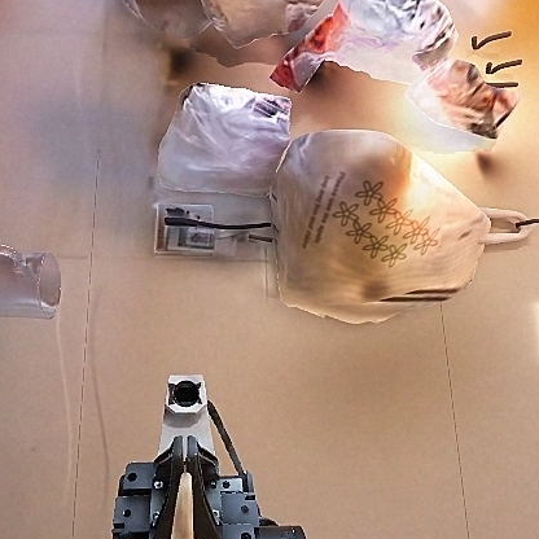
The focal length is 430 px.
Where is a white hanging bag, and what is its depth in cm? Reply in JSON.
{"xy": [207, 140], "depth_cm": 67.1}
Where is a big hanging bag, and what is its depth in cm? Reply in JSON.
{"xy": [332, 188], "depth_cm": 58.3}
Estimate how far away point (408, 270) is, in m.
0.66
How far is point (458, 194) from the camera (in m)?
0.65
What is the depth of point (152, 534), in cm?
27.6
